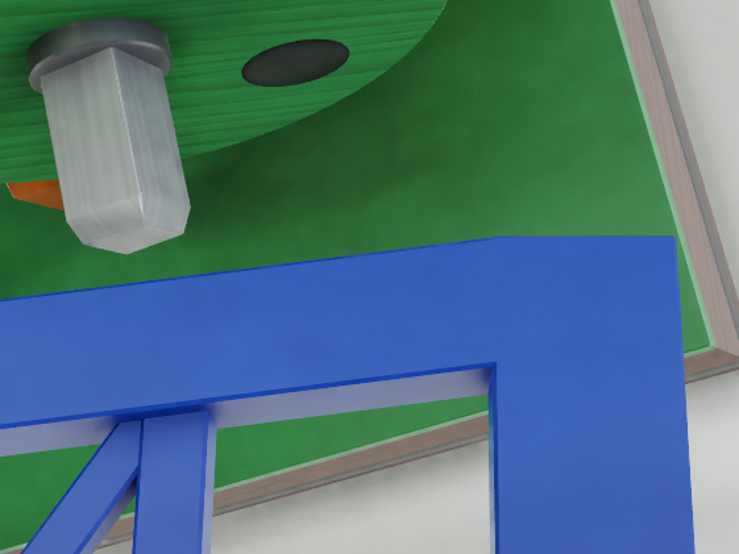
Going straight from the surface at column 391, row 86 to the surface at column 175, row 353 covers 132 millimeters.
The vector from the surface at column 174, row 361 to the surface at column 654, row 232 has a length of 119 millimeters.
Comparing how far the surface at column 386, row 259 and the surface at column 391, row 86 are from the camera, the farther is the surface at column 391, row 86.
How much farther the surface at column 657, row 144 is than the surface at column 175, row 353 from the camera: 111 millimeters.
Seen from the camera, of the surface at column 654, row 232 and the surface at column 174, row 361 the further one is the surface at column 654, row 232.
